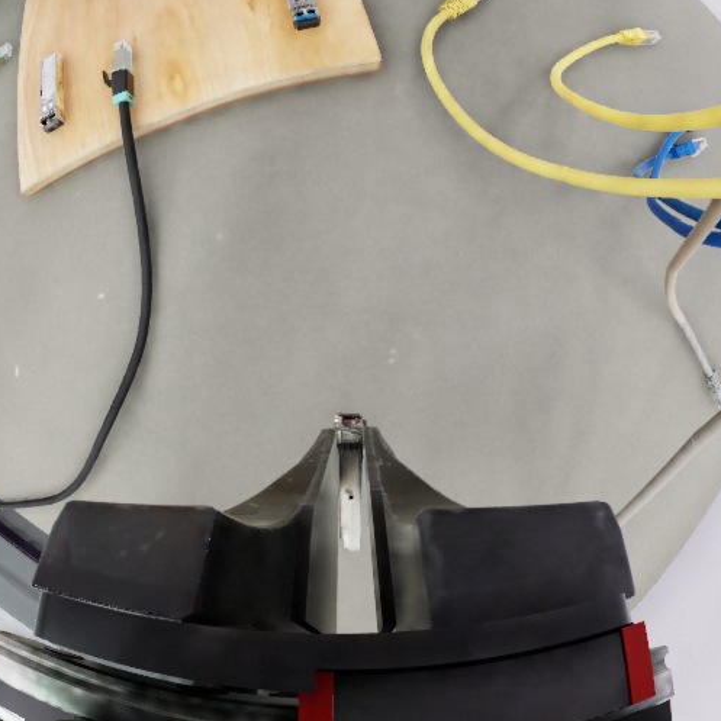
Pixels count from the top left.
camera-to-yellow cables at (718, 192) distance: 6.8 centimeters
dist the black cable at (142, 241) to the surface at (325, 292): 10.2 centimeters
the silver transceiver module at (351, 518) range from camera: 14.6 centimeters
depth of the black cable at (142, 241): 18.3 centimeters
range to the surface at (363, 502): 22.7 centimeters
